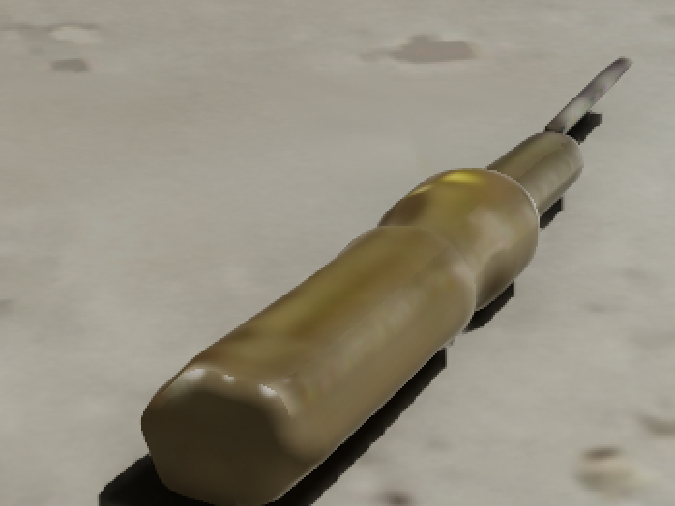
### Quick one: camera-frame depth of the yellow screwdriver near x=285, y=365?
Its depth is about 29.0 cm.

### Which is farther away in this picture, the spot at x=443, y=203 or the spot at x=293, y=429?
Farther: the spot at x=443, y=203

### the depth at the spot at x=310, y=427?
I'd say 28.9 cm.

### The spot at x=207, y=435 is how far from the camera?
The spot at x=207, y=435 sits about 29.1 cm away.

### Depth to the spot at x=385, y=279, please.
I'd estimate 31.3 cm.

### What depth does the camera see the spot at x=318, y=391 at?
Close to 29.1 cm.

